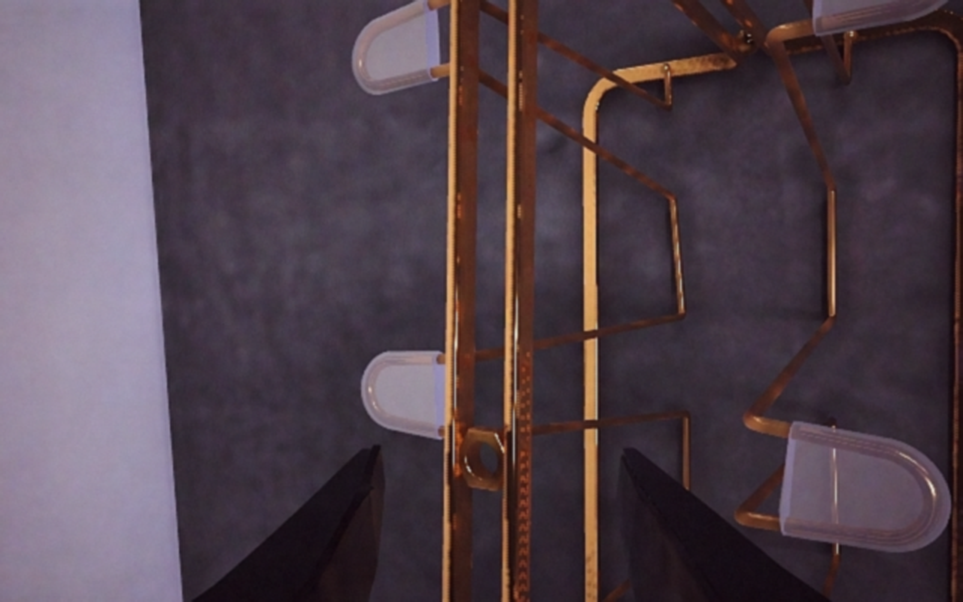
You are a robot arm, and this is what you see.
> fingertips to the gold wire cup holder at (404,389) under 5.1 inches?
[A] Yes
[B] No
[A] Yes
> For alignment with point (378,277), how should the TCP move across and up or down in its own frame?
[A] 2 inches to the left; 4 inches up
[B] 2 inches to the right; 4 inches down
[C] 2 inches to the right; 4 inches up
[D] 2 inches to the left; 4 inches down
[D] 2 inches to the left; 4 inches down
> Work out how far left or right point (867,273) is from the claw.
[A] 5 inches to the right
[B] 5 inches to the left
[A] 5 inches to the right
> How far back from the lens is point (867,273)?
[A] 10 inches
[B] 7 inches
[A] 10 inches
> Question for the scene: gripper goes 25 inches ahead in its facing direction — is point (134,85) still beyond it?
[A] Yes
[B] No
[B] No
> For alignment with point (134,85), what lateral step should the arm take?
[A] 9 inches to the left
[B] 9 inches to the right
[A] 9 inches to the left
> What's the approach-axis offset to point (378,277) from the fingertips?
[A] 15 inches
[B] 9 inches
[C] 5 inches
[B] 9 inches
